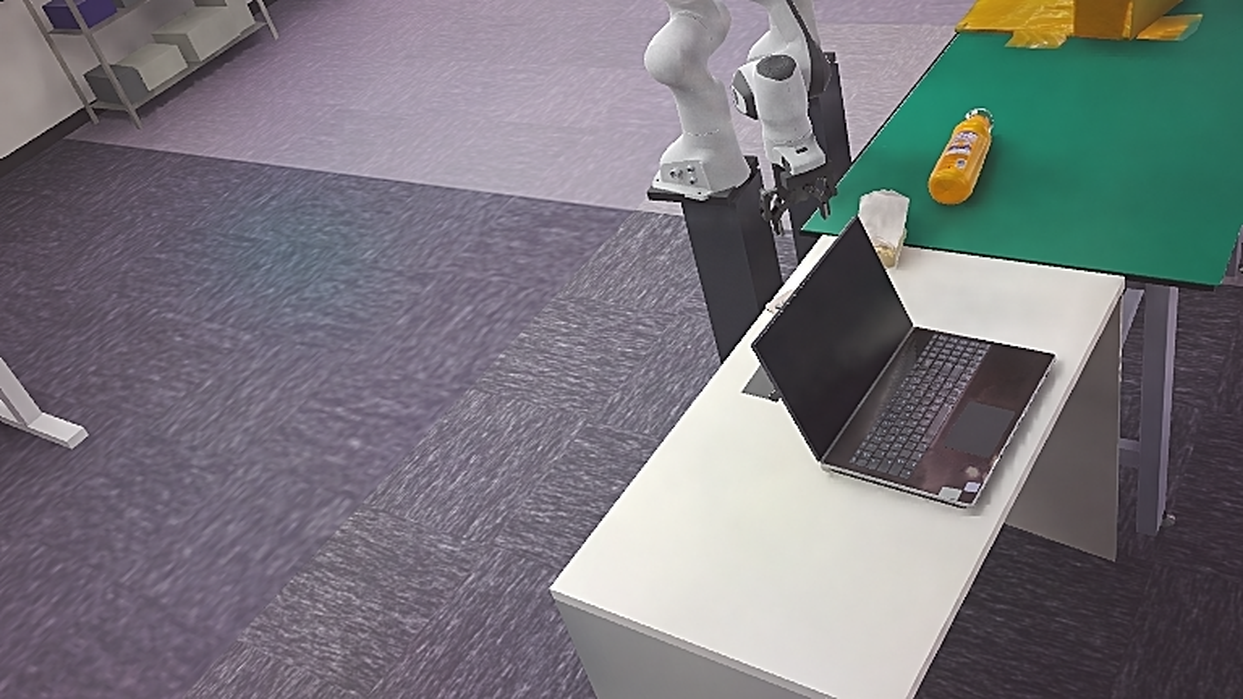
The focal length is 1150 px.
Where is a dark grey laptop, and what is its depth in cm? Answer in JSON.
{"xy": [933, 384], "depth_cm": 195.3}
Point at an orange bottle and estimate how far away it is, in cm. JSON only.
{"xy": [950, 167], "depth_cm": 234.2}
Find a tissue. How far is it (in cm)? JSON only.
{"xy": [882, 204], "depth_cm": 234.2}
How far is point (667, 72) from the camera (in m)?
2.322
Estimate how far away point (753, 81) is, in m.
2.023
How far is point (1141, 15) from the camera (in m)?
2.699
